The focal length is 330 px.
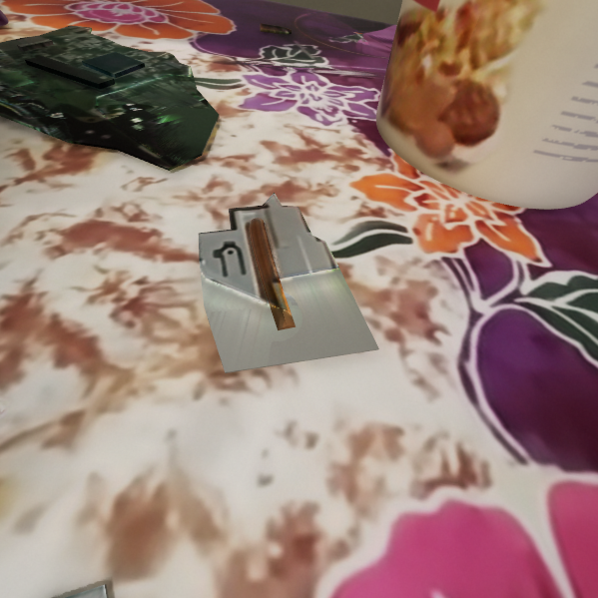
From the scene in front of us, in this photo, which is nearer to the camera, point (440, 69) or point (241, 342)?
point (241, 342)

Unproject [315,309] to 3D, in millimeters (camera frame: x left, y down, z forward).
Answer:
(-6, 4, 118)

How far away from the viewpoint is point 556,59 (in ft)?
0.424

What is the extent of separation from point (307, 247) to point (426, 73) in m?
0.114

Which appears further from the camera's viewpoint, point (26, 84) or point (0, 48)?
point (0, 48)

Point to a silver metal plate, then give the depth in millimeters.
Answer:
(256, 309), 115 millimeters

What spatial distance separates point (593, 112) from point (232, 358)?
0.182m

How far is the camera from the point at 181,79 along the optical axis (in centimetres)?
22.5

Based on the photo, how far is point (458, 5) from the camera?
5.51 inches

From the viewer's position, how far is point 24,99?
0.185m

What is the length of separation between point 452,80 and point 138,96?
0.180m

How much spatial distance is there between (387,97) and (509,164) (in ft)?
0.276

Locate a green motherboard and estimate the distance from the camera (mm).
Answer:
[115,95], 201 mm

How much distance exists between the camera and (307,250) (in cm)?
13.7

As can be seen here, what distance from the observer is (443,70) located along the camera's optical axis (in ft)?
0.513

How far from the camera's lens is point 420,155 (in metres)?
0.187

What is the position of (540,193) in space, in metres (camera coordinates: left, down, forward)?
(-0.129, -0.057, 0.173)

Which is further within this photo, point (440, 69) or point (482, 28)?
point (440, 69)

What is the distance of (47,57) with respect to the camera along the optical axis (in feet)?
0.720
